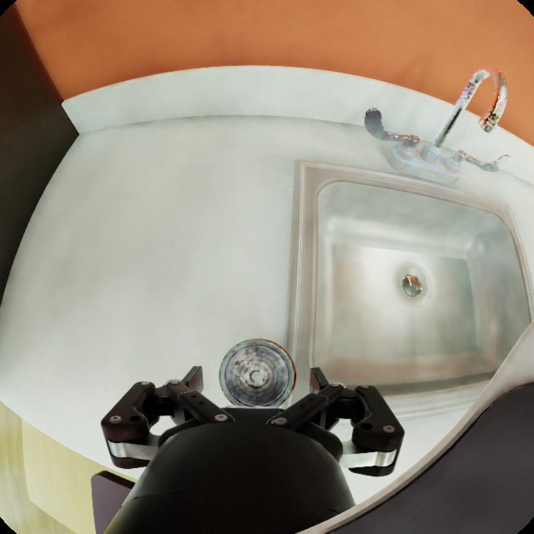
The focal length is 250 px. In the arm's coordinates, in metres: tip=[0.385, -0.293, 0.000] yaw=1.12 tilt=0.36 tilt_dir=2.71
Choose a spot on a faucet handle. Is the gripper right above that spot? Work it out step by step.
Faucet handle: at (376, 129)
Going straight down, the gripper lands at: (259, 371)
Error right in the picture ≈ 0.167 m
Error up in the picture ≈ 0.309 m
Picture right, in the arm's axes = (cos(yaw), sin(yaw)) = (cos(1.12), sin(1.12)) = (0.436, 0.900)
Picture up, in the arm's axes = (-sin(yaw), cos(yaw)) = (-0.900, 0.436)
Move = error right × picture right + error up × picture up = 0.167 × (0.436, 0.900) + 0.309 × (-0.900, 0.436) = (-0.205, 0.285) m
Target = tip + move = (0.385, -0.293) + (-0.205, 0.285) = (0.180, -0.008) m
Length of the move = √((-0.205)² + 0.285²) = 0.351 m
Lined up (within 0.02 m)? 0.351 ≥ 0.02, so no
